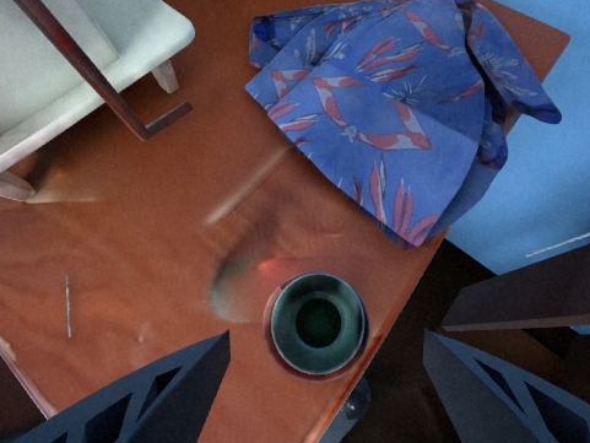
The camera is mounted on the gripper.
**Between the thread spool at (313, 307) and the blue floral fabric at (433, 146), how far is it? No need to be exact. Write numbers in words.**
sixteen centimetres

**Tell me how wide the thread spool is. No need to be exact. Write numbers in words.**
three centimetres

